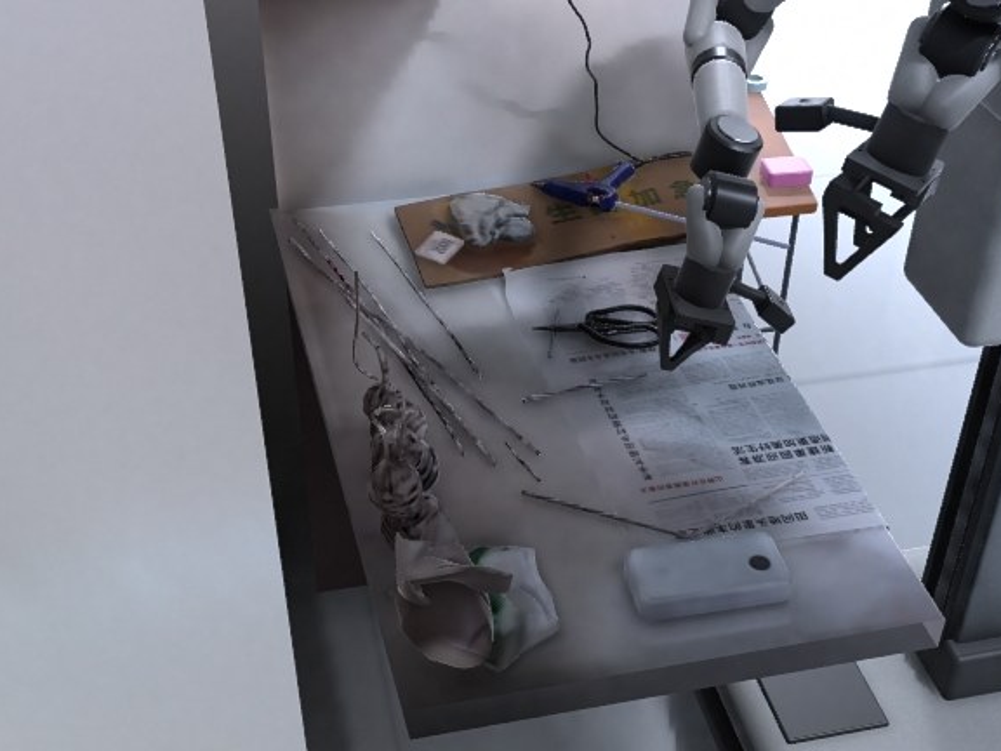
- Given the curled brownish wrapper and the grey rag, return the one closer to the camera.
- The curled brownish wrapper
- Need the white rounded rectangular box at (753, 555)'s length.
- Approx. 0.15m
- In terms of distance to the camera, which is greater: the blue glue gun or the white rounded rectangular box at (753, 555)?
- The blue glue gun
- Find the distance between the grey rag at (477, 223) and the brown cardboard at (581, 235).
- Approx. 0.14m
